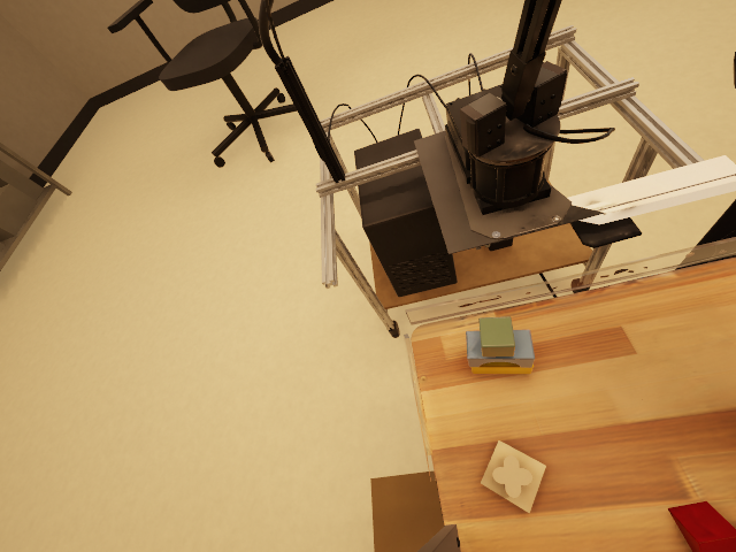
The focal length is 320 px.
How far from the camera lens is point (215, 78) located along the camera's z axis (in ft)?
4.695

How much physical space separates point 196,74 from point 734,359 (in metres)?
1.845

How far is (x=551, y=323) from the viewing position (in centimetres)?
36.5

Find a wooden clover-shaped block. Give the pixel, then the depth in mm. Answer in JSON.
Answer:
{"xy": [511, 483], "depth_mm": 274}

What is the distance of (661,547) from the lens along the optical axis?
0.832 ft

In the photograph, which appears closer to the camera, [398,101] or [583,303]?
[583,303]

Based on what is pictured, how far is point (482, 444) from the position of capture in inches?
12.84

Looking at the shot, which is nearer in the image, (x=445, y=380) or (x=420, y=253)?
(x=445, y=380)

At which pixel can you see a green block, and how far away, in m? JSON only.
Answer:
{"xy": [492, 334], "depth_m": 0.290}

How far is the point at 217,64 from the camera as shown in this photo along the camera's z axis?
1390mm

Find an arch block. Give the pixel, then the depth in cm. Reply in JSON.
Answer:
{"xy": [522, 353], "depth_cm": 30.2}

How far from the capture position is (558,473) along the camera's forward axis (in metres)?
0.296

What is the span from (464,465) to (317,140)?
490mm

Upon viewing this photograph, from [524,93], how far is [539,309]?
232 mm

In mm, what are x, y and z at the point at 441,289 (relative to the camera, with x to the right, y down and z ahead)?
(190, 34, 841)

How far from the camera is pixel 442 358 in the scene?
0.383m

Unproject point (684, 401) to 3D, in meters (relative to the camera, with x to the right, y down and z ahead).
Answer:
(0.289, 0.115, 0.294)

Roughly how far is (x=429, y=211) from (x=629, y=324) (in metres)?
0.355

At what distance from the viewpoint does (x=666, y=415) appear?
0.293 meters

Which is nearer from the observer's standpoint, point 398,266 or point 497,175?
point 497,175
